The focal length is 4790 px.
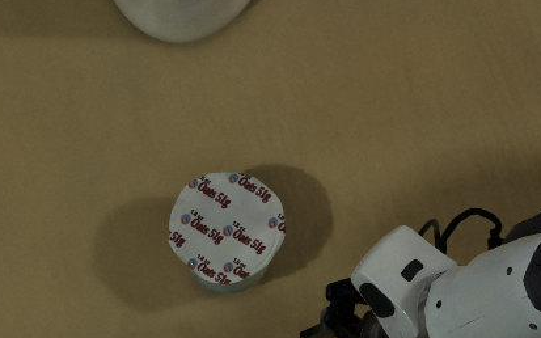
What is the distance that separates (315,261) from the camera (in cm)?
404.4

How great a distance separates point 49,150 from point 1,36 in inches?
4.28

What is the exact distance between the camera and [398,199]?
159.77 inches

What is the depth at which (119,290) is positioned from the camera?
13.243 ft

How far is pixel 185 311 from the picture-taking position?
13.230ft

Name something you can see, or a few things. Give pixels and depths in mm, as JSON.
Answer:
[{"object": "small cup", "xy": [225, 243], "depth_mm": 3966}]

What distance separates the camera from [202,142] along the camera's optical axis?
4069 millimetres

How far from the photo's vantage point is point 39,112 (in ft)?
13.369

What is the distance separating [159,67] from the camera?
408.6 centimetres

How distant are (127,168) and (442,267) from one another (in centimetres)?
51.8

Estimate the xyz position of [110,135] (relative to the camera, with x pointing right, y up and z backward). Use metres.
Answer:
(-0.136, 0.028, -4.070)

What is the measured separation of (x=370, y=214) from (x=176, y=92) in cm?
19.6

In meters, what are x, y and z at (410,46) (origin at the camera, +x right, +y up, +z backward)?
(0.120, 0.105, -4.092)

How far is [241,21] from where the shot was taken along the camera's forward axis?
4096 millimetres
